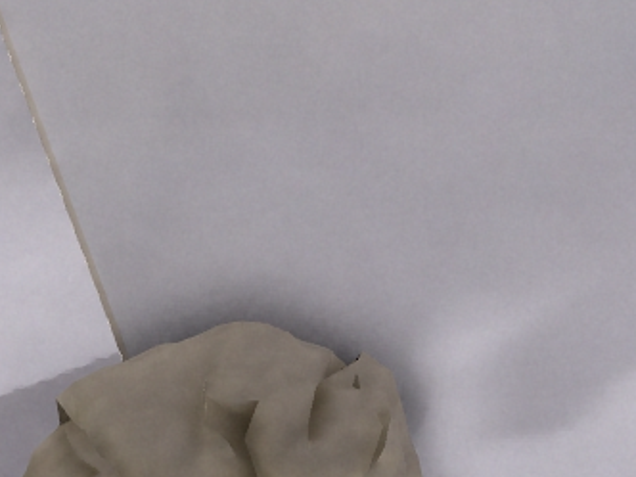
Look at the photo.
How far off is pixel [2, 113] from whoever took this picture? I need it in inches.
9.8

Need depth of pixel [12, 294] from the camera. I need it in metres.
0.246

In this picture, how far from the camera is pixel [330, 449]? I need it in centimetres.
7.8

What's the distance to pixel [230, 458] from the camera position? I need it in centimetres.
7.4

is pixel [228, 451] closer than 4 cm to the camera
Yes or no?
no

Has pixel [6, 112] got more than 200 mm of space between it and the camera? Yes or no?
yes

